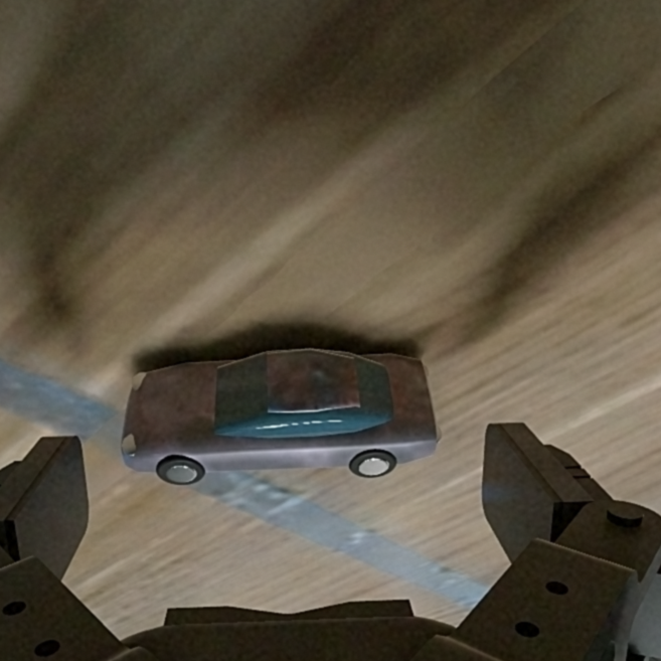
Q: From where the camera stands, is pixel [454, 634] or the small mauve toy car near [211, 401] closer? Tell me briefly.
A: That's pixel [454, 634].
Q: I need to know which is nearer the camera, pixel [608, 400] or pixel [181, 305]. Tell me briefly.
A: Pixel [181, 305] is closer.
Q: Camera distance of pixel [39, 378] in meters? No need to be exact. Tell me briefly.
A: Pixel [39, 378] sits about 0.17 meters away.
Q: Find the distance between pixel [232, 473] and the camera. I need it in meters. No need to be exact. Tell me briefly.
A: About 0.21 meters from the camera.
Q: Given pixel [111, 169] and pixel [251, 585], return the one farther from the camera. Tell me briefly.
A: Pixel [251, 585] is more distant.
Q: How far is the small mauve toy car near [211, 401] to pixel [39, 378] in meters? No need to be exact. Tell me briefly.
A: Approximately 0.05 meters.
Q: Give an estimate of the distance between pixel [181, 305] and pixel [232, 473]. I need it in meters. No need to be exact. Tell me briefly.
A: roughly 0.07 meters
